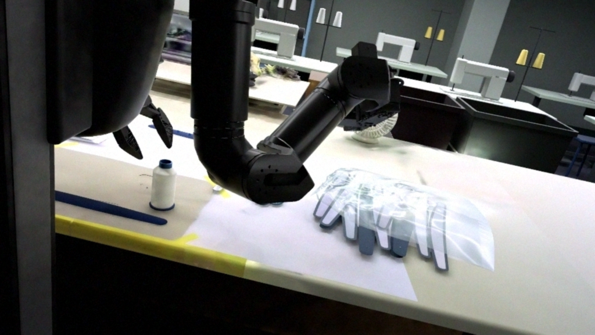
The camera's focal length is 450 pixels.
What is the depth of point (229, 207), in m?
1.110
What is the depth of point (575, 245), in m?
1.301
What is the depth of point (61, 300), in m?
1.760
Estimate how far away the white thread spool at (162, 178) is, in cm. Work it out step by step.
Real size ≈ 11.8 cm
Edge pixels: (161, 211), (164, 159)
Apparent size = √((164 − 161)² + (211 − 159)²) = 52 px
Distance from the camera = focal length × real size / apparent size = 450 × 11.8 / 52 = 102.1 cm
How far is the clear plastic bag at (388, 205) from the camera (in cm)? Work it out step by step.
Real size ≈ 48.5 cm
Edge pixels: (320, 185), (493, 238)
Apparent size = √((493 − 320)² + (238 − 185)²) = 181 px
Distance from the camera = focal length × real size / apparent size = 450 × 48.5 / 181 = 120.6 cm
